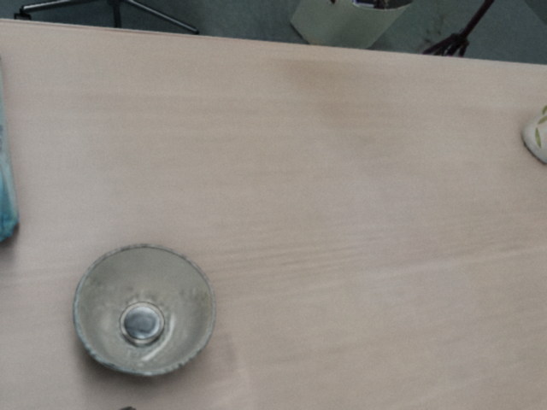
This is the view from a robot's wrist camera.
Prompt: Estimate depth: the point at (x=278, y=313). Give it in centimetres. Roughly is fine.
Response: About 31cm.

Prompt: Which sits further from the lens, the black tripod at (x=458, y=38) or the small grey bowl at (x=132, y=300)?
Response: The black tripod.

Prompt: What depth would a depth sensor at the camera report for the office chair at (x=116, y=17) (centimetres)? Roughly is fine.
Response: About 143cm.

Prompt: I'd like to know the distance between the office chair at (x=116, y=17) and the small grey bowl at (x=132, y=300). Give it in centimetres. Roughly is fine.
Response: About 137cm.

